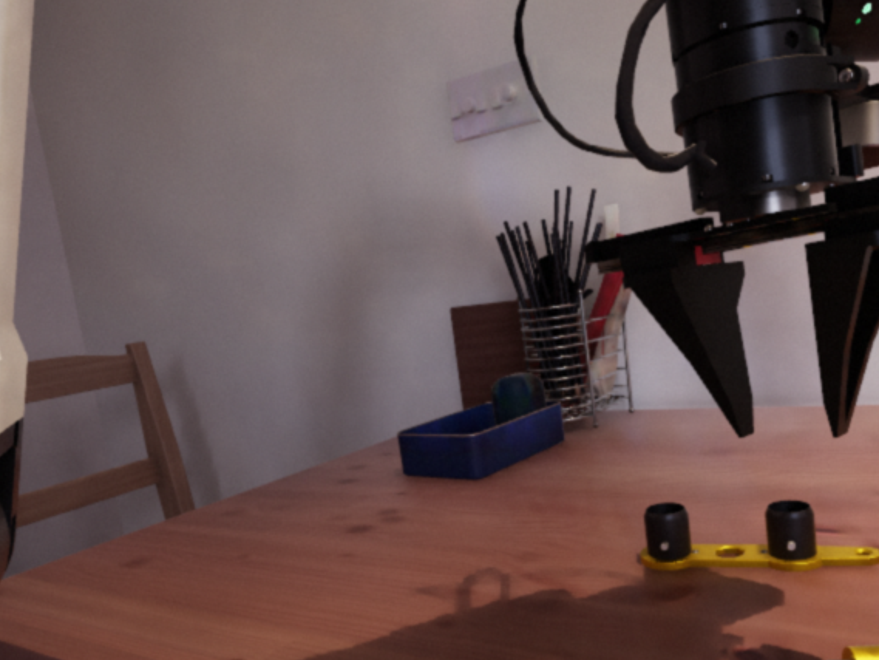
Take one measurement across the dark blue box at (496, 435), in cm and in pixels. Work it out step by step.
Real span ≈ 19.1 cm
Opposite edges: (401, 468), (562, 414)
Span in the image = √((562 - 401)² + (468 - 414)²) = 170 px
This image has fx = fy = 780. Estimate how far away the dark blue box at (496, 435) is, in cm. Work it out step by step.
Distance from the camera = focal length × real span / span in the image = 780 × 19.1 / 170 = 87.6 cm
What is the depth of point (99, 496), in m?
1.256
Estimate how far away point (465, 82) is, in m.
1.099
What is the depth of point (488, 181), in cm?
112.0
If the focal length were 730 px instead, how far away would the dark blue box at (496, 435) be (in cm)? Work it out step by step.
Distance from the camera = focal length × real span / span in the image = 730 × 19.1 / 170 = 82.0 cm
